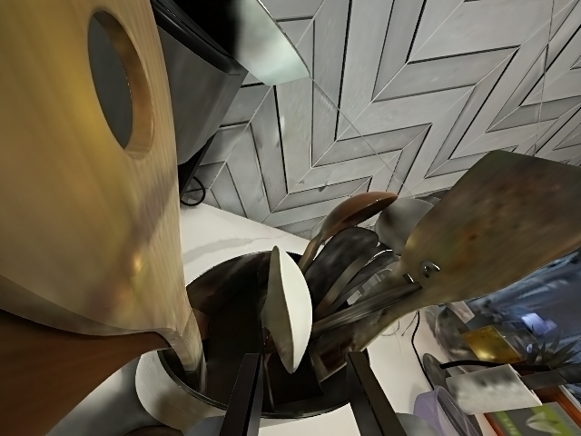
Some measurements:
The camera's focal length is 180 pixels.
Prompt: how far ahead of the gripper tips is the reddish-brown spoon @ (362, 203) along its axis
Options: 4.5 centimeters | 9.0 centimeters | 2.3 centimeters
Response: 4.5 centimeters

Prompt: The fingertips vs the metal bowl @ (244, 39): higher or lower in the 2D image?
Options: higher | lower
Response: lower

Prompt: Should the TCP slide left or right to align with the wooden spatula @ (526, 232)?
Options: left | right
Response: right

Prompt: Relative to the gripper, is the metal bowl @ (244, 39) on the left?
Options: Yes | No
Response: Yes

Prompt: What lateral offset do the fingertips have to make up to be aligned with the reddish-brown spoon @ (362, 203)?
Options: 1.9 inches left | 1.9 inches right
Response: 1.9 inches right

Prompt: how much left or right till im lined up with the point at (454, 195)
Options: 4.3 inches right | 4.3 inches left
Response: 4.3 inches right

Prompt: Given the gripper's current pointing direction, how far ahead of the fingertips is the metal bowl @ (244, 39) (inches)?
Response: 0.6 inches

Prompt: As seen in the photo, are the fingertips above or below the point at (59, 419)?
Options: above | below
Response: above

